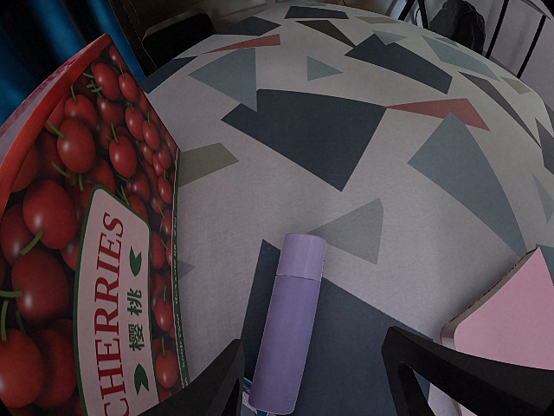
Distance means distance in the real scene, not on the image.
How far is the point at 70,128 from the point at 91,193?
2.9 centimetres

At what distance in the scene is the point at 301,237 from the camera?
0.104 metres

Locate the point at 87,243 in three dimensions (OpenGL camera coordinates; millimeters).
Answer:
(-73, -14, -68)

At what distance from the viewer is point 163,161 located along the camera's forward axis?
0.502ft

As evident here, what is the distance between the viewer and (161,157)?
5.95 inches

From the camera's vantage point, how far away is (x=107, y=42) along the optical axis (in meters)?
0.086

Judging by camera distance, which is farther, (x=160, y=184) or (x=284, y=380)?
(x=160, y=184)

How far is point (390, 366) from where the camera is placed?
0.214 ft

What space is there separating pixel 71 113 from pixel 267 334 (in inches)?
4.97

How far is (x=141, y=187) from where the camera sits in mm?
118

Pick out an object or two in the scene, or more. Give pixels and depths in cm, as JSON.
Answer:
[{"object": "lavender tube", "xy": [302, 263], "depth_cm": 9.8}]

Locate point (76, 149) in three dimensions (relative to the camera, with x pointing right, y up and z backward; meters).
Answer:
(-0.082, 0.024, -0.068)

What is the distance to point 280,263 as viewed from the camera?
0.336ft

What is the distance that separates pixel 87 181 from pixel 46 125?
0.031 meters

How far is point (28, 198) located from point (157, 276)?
83mm

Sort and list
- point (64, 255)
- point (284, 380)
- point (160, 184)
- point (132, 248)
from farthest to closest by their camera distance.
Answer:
point (160, 184), point (132, 248), point (284, 380), point (64, 255)

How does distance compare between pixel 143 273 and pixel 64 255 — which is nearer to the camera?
pixel 64 255

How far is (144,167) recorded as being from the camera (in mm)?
124
